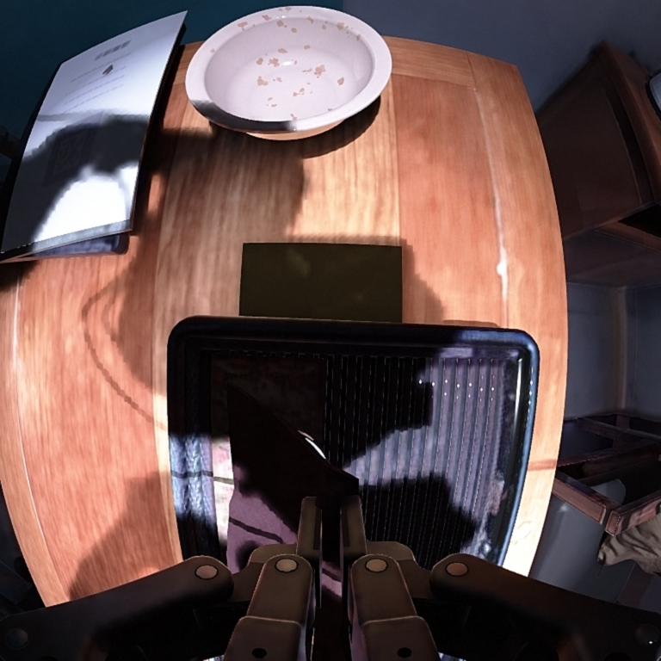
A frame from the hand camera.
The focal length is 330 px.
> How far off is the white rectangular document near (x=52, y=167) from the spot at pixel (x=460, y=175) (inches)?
roughly 16.6 in
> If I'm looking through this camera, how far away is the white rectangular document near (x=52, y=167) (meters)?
Close to 0.231 m.
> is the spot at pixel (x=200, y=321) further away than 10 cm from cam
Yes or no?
yes
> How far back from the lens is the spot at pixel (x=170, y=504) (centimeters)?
About 25.2 cm from the camera.
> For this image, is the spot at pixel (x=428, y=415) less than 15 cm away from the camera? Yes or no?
no
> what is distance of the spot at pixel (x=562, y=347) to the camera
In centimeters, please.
Maybe 26.2 cm.
